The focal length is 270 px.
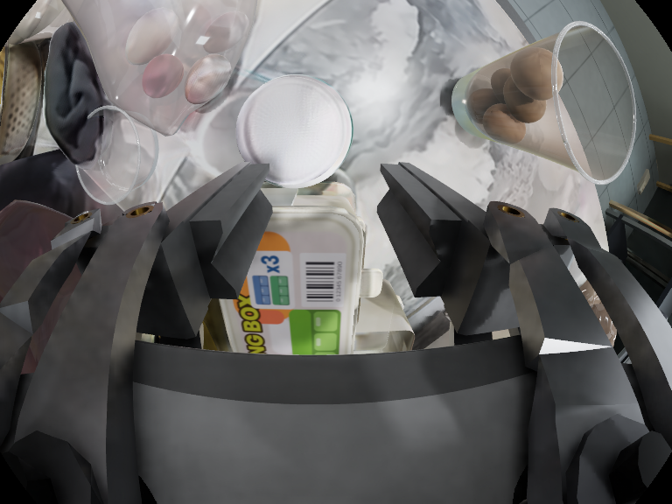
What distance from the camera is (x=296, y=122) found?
11.3 cm

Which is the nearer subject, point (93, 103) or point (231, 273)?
point (231, 273)

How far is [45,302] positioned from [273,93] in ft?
0.383

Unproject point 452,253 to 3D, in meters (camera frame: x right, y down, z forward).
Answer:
(0.027, 0.000, 0.058)

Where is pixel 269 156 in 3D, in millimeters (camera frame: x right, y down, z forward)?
(-31, -45, 119)

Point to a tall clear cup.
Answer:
(516, 109)

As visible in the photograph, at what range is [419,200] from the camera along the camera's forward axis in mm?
64

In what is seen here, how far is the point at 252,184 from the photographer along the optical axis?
0.076 meters

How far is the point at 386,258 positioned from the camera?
0.807 feet

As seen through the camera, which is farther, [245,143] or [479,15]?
[479,15]

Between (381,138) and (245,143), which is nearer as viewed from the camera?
(245,143)

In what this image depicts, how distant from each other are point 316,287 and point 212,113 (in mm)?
163

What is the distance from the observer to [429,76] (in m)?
0.178

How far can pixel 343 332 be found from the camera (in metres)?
0.165

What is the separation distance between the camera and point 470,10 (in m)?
0.148

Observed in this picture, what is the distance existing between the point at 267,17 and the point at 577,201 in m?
0.376

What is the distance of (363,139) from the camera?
20.0 centimetres

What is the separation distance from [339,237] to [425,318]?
18.1cm
